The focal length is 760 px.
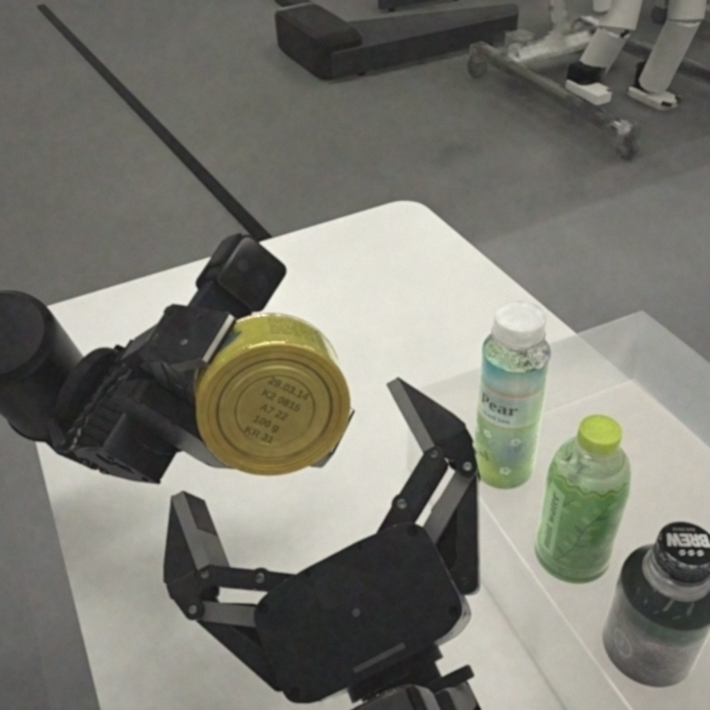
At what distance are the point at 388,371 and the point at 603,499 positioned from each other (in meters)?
0.324

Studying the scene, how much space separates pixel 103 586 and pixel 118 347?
21.7cm

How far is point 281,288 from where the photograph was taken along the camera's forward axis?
94.5cm

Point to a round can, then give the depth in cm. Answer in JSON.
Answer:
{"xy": [252, 408], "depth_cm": 35.9}

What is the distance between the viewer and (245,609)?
0.326 metres

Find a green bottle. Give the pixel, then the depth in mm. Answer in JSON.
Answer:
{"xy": [578, 476], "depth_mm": 540}

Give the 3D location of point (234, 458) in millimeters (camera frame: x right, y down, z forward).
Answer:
(-59, 50, 367)

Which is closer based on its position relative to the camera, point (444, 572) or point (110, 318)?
point (444, 572)

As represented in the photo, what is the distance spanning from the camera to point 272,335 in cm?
35.1

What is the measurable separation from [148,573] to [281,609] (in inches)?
14.79

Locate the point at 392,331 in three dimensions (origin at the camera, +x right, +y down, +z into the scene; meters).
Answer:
(0.043, -0.028, 0.872)

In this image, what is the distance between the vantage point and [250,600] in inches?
24.35

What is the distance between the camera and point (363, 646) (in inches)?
11.58

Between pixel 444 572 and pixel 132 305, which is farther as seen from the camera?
pixel 132 305

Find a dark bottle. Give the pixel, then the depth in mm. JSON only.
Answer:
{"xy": [644, 628], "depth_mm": 501}

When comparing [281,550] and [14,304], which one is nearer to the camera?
[14,304]

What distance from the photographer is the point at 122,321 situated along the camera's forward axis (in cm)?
91.0

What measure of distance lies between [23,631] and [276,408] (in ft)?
4.495

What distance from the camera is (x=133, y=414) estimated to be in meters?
0.443

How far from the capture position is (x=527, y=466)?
2.196ft
